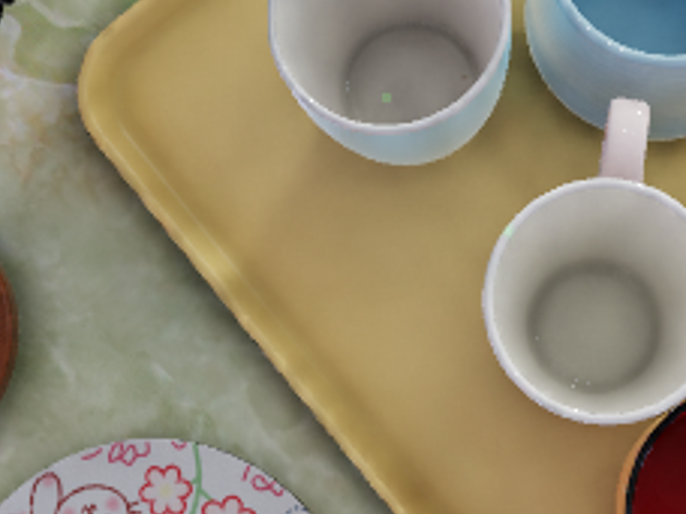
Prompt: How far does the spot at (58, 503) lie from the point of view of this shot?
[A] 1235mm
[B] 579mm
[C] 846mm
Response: [B]

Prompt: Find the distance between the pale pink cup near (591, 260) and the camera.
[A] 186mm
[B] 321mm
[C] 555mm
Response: [C]

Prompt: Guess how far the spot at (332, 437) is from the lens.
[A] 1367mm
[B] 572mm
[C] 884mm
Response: [B]

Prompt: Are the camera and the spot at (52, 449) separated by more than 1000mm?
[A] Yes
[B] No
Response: [B]

